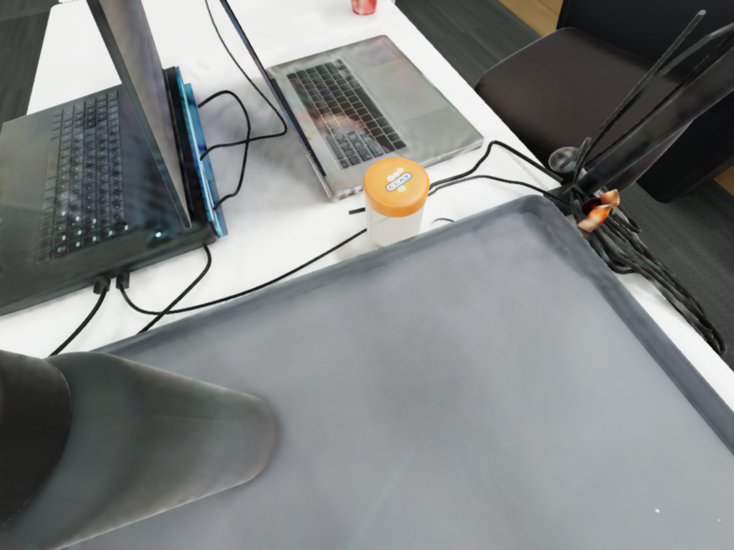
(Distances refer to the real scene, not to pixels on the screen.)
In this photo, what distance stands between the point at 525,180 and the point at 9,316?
27.11 inches

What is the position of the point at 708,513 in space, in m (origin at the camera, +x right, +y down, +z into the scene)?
(0.287, 0.201, 0.256)

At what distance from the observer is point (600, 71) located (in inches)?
34.44

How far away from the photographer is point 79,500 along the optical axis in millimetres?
108

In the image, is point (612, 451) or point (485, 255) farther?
point (485, 255)

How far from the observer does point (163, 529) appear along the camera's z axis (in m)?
0.266

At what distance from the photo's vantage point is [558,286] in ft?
1.169

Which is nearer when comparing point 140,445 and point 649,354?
point 140,445

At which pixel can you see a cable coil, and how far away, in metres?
[700, 316], 0.325 metres

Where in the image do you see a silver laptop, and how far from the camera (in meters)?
(374, 98), 0.515 meters

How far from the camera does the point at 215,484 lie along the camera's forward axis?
0.654ft

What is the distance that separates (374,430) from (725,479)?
30.8cm

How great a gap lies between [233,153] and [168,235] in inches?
7.26

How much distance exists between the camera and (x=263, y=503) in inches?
10.70

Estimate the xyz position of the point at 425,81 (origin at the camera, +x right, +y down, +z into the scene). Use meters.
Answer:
(0.102, -0.336, 0.530)

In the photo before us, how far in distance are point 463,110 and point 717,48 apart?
0.319m

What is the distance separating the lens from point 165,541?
0.859ft

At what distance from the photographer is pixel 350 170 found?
0.440m
